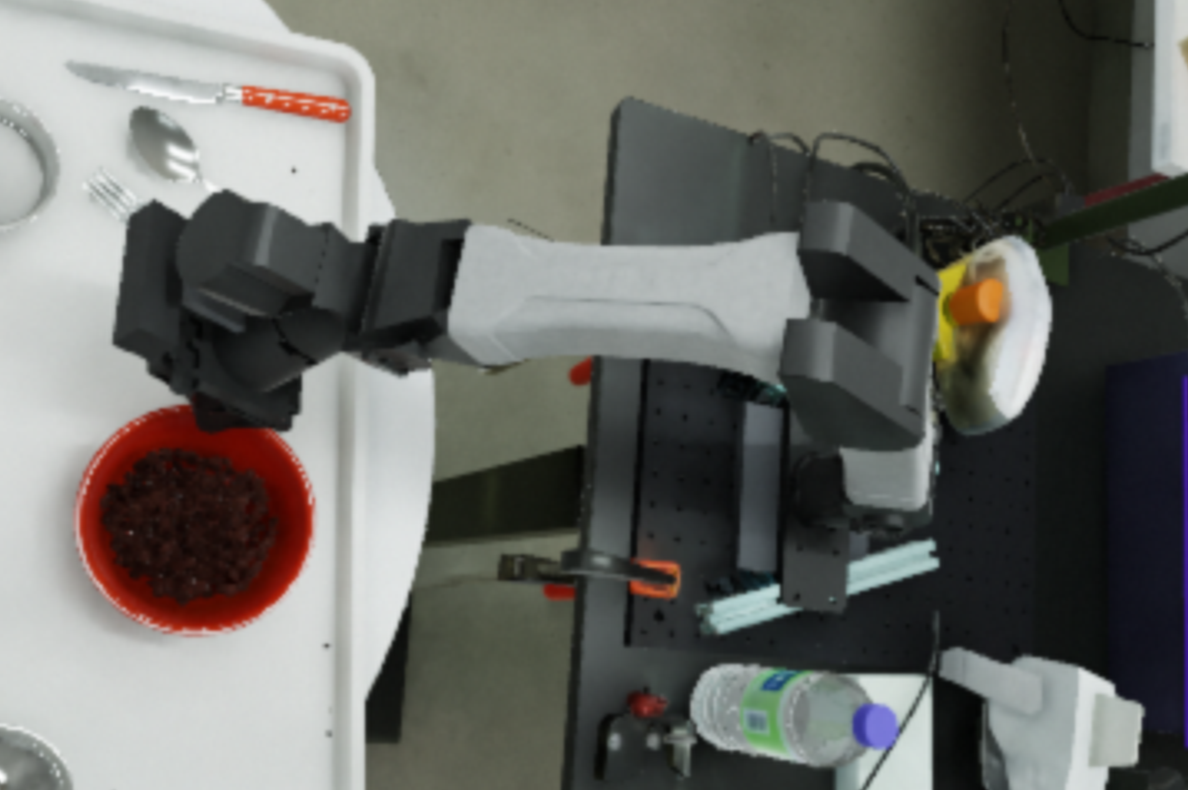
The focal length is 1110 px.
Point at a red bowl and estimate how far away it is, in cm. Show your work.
Pixel: (263, 446)
Endpoints: (80, 491), (308, 557)
Apparent size = sqrt((308 - 80)^2 + (557 - 491)^2) = 237 px
Real size ≈ 15.9 cm
Distance from the camera = focal length * real size / apparent size = 1110 * 15.9 / 237 = 74.5 cm
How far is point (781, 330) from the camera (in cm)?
52.7
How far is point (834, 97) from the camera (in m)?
2.153
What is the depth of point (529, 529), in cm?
117.1
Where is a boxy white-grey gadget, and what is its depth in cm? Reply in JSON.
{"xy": [1073, 748], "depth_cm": 90.2}
